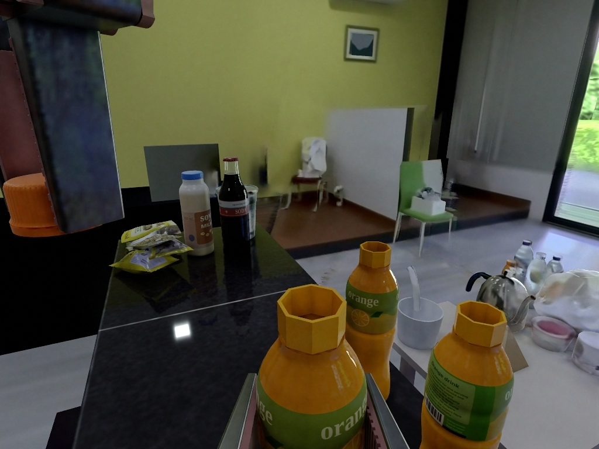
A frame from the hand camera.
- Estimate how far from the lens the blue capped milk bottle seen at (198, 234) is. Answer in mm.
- Around 645 mm.
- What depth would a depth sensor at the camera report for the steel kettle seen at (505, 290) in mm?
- Around 1093 mm.
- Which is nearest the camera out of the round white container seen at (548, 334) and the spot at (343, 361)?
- The spot at (343, 361).
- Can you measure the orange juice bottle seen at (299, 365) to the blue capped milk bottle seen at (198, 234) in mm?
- Around 557 mm.
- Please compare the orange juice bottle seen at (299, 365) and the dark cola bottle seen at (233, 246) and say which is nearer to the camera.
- The orange juice bottle.
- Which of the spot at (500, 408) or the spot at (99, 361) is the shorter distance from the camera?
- The spot at (500, 408).
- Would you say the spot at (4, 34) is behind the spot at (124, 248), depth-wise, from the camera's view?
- No.
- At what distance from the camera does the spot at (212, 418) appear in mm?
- Around 314 mm.
